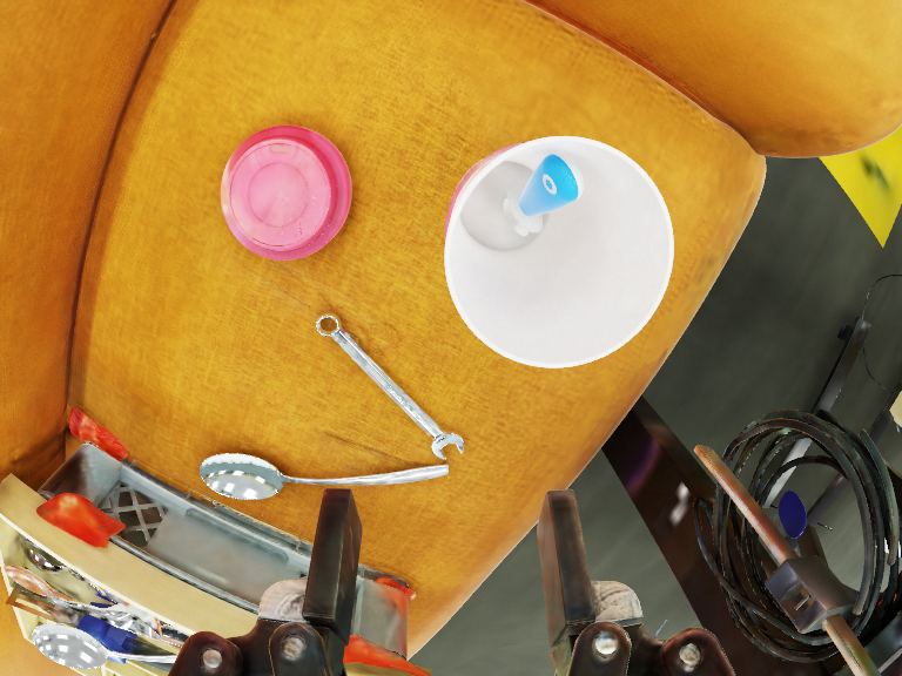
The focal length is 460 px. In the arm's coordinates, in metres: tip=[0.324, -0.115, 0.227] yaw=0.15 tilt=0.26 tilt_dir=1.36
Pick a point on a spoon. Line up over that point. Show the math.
Spoon: at (120, 616)
Going straight down, the gripper lands at: (418, 275)
Offset right in the image ≈ -0.297 m
Offset up in the image ≈ -0.261 m
Image right, in the arm's axes = (cos(yaw), sin(yaw)) = (cos(0.15), sin(0.15)) = (0.989, 0.149)
Image up, in the arm's axes = (-sin(yaw), cos(yaw)) = (-0.149, 0.989)
Move = offset right × image right + offset up × image up = -0.297 × (0.989, 0.149) + (-0.261) × (-0.149, 0.989) = (-0.255, -0.302) m
New position = tip + move = (0.324, -0.115) + (-0.255, -0.302) = (0.069, -0.417) m
Length of the move = √((-0.255)² + (-0.302)²) = 0.395 m
Lined up already (within 0.02 m)? 0.395 ≥ 0.02, so no
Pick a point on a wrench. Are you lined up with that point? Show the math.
Wrench: at (398, 397)
Going straight down, the gripper lands at: (418, 275)
Offset right in the image ≈ -0.020 m
Offset up in the image ≈ -0.099 m
Image right, in the arm's axes = (cos(yaw), sin(yaw)) = (cos(0.15), sin(0.15)) = (0.989, 0.149)
Image up, in the arm's axes = (-sin(yaw), cos(yaw)) = (-0.149, 0.989)
Move = offset right × image right + offset up × image up = -0.020 × (0.989, 0.149) + (-0.099) × (-0.149, 0.989) = (-0.005, -0.101) m
New position = tip + move = (0.324, -0.115) + (-0.005, -0.101) = (0.319, -0.216) m
Length of the move = √((-0.005)² + (-0.101)²) = 0.101 m
Lined up (within 0.02 m)? 0.101 ≥ 0.02, so no
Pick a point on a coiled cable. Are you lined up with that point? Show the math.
Coiled cable: at (739, 608)
Going straight down, the gripper lands at: (418, 275)
Offset right in the image ≈ 0.211 m
Offset up in the image ≈ -0.185 m
Image right, in the arm's axes = (cos(yaw), sin(yaw)) = (cos(0.15), sin(0.15)) = (0.989, 0.149)
Image up, in the arm's axes = (-sin(yaw), cos(yaw)) = (-0.149, 0.989)
Move = offset right × image right + offset up × image up = 0.211 × (0.989, 0.149) + (-0.185) × (-0.149, 0.989) = (0.236, -0.152) m
New position = tip + move = (0.324, -0.115) + (0.236, -0.152) = (0.560, -0.267) m
Length of the move = √(0.236² + (-0.152)²) = 0.281 m
Lined up (within 0.02 m)? 0.281 ≥ 0.02, so no
